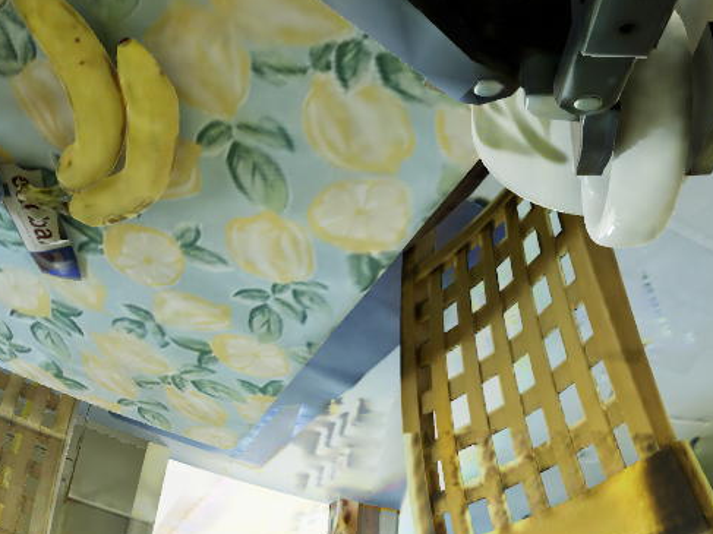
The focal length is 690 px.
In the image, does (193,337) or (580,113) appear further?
(193,337)

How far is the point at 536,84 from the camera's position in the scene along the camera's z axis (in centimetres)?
12.2

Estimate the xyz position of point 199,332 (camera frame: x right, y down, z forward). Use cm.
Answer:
(-14.9, 6.3, 64.7)

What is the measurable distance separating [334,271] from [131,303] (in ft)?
0.693

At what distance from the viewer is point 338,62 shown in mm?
394

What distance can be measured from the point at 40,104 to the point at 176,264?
0.176 m

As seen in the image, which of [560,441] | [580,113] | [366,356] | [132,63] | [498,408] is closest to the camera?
[580,113]

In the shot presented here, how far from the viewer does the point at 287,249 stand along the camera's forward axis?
53.3 cm

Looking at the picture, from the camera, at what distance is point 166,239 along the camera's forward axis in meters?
0.544

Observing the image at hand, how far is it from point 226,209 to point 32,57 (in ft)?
0.584

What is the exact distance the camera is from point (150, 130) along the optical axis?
0.411 meters

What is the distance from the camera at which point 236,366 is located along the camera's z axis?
0.688 metres

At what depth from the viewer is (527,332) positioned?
718mm

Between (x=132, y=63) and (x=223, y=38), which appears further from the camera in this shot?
(x=223, y=38)

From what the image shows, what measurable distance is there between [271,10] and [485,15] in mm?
286

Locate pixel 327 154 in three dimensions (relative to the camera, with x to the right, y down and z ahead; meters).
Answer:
(-0.020, -0.073, 0.452)

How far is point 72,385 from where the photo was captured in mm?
787

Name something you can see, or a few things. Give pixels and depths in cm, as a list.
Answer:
- bananas (97, 136): 41.6 cm
